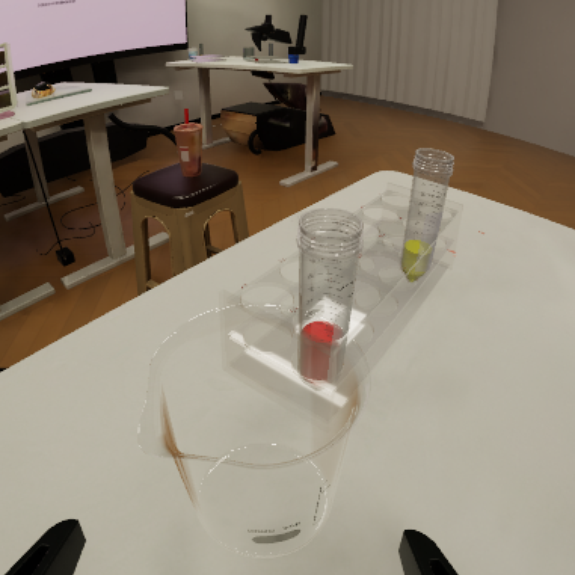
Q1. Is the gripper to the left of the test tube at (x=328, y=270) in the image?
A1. yes

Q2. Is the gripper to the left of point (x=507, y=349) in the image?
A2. yes

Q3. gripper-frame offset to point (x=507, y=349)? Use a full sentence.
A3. Move the gripper 18.9 centimetres right, 2.1 centimetres down and 18.0 centimetres forward.

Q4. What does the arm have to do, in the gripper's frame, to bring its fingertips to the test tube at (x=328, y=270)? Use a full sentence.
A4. It's 3.5 centimetres right, 5.9 centimetres up and 10.1 centimetres forward in the gripper's frame.

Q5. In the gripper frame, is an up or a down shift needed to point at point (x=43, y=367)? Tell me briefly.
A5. The gripper should go down.

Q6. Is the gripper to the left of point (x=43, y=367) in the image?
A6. no

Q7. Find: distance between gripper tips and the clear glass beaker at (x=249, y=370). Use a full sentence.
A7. The clear glass beaker at (x=249, y=370) lies roughly 9.2 centimetres from the fingertips.

